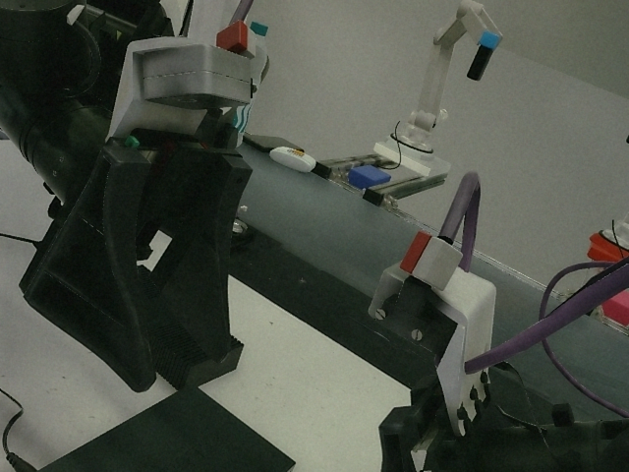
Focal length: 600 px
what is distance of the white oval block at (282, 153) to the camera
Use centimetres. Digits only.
113.9
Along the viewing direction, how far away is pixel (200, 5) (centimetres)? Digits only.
59.9
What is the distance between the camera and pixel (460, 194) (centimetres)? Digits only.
26.1
